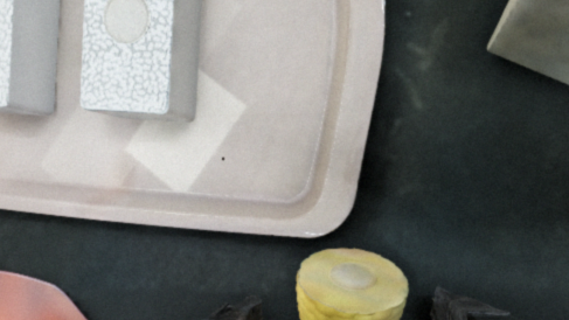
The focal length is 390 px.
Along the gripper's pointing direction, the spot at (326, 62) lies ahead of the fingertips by 0.045 m.
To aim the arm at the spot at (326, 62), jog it 0.007 m left and 0.079 m up.
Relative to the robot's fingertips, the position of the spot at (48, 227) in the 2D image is higher.
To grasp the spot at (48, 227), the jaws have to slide left.
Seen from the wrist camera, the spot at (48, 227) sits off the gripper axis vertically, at 0.008 m up.
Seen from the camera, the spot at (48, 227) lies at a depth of 0.179 m.
